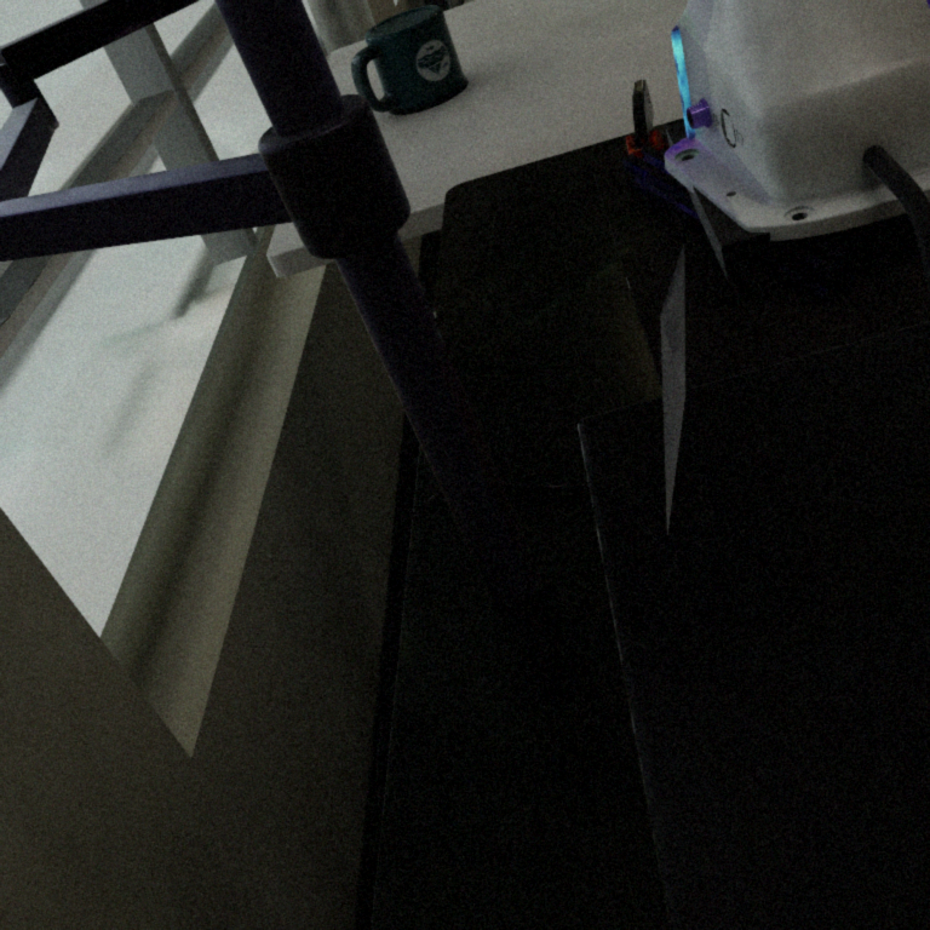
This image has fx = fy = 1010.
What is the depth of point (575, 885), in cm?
35.3
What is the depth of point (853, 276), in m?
0.588
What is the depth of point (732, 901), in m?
0.253
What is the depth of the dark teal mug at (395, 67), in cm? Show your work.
True size: about 12.8 cm
Endpoints: (353, 83), (454, 46)
Size in pixels = sqrt((454 - 353)^2 + (83 - 46)^2) = 108 px
Depth = focal length * true size / size in pixels = 1010 * 12.8 / 108 = 119.7 cm
